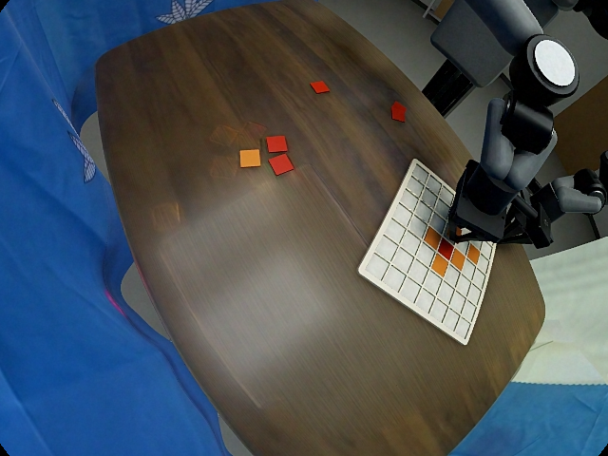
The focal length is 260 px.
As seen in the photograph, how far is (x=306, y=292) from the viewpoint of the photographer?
0.292 m

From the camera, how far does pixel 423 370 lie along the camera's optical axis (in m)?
0.289

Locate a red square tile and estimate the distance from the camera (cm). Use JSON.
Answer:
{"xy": [280, 143], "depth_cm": 33.9}

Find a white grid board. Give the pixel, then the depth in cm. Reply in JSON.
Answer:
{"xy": [412, 209], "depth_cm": 35.2}

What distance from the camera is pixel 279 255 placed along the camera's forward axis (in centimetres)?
29.9

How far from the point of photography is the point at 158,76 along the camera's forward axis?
341 mm

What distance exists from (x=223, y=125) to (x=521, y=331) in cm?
63.7

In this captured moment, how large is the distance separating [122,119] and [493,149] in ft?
1.616

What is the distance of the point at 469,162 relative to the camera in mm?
279

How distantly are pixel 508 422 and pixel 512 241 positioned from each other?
1.009ft

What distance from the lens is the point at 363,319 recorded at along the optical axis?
0.296 m

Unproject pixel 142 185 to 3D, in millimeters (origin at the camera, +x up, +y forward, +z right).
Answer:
(55, 286, -210)

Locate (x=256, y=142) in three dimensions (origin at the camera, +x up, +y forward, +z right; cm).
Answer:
(11.7, 33.6, -6.6)

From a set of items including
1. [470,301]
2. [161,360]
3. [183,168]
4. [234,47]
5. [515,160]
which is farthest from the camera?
[234,47]

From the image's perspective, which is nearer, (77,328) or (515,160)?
(77,328)

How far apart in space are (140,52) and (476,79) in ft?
2.271

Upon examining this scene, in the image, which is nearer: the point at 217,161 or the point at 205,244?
the point at 205,244

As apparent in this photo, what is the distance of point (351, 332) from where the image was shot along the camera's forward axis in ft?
0.946

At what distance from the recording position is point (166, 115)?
322mm
